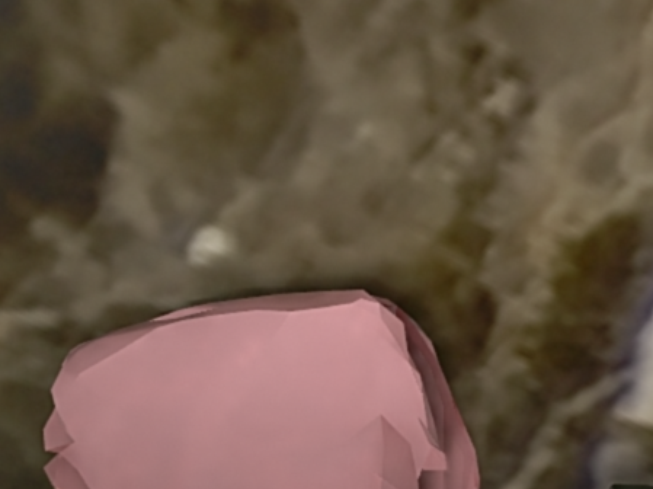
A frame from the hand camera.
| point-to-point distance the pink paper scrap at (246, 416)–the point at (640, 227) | 0.039 m. |
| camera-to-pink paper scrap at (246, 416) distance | 0.151 m. |
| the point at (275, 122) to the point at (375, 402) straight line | 0.025 m. |
